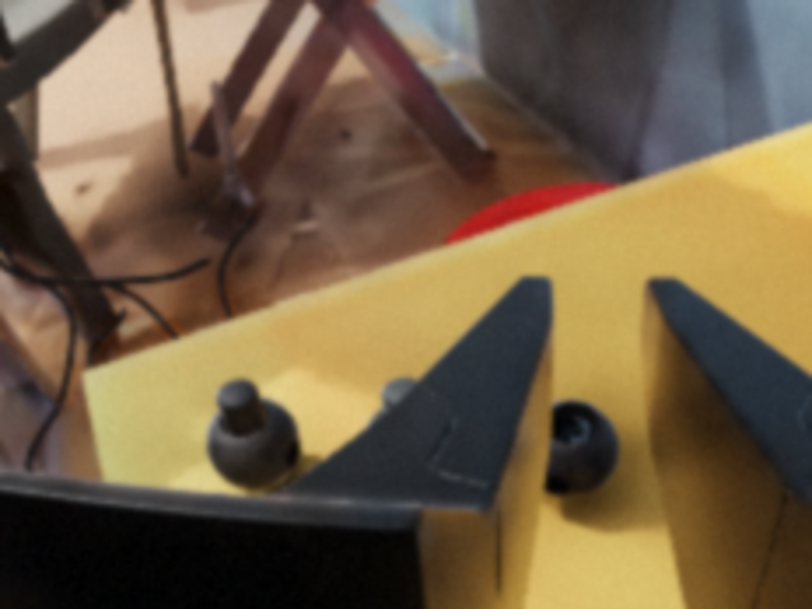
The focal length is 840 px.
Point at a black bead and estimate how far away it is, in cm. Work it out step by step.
Position in the image: (229, 460)
Edges: (207, 442), (300, 442)
Apparent span = 300 - 207 = 93 px
Real span ≈ 1.7 cm
Depth = focal length * real span / apparent span = 840 * 1.7 / 93 = 15.4 cm
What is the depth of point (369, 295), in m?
0.20
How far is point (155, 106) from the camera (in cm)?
133.9
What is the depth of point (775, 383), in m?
0.07
